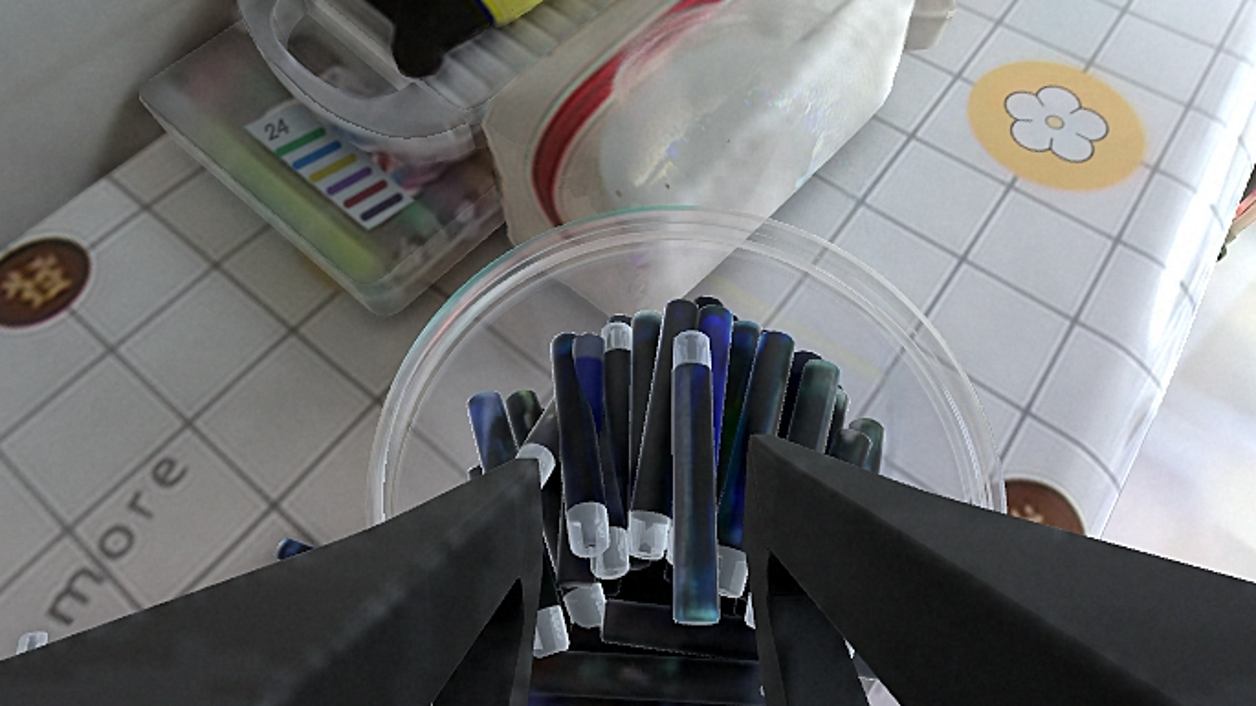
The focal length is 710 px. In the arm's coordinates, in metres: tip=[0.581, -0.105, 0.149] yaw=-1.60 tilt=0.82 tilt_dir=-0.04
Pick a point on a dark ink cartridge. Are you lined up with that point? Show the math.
Dark ink cartridge: at (688, 538)
Spot straight below the gripper: (639, 561)
Error right in the image ≈ 0.008 m
Error up in the image ≈ 0.001 m
Image right, in the arm's axes = (cos(yaw), sin(yaw)) = (cos(-1.60), sin(-1.60)) = (-0.029, -1.000)
Image up, in the arm's axes = (-sin(yaw), cos(yaw)) = (1.000, -0.029)
Move = error right × image right + error up × image up = 0.008 × (-0.029, -1.000) + 0.001 × (1.000, -0.029) = (0.001, -0.008) m
Target = tip + move = (0.581, -0.105) + (0.001, -0.008) = (0.582, -0.113) m
Distance to move = √(0.001² + (-0.008)²) = 0.008 m
Lined up (within 0.02 m)? 0.008 < 0.02, so yes
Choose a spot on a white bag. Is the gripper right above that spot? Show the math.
White bag: at (752, 63)
Spot straight below the gripper: (639, 561)
Error right in the image ≈ 0.039 m
Error up in the image ≈ 0.169 m
Image right, in the arm's axes = (cos(yaw), sin(yaw)) = (cos(-1.60), sin(-1.60)) = (-0.029, -1.000)
Image up, in the arm's axes = (-sin(yaw), cos(yaw)) = (1.000, -0.029)
Move = error right × image right + error up × image up = 0.039 × (-0.029, -1.000) + 0.169 × (1.000, -0.029) = (0.168, -0.044) m
Target = tip + move = (0.581, -0.105) + (0.168, -0.044) = (0.749, -0.149) m
Distance to move = √(0.168² + (-0.044)²) = 0.174 m
Lined up (within 0.02 m)? 0.174 ≥ 0.02, so no
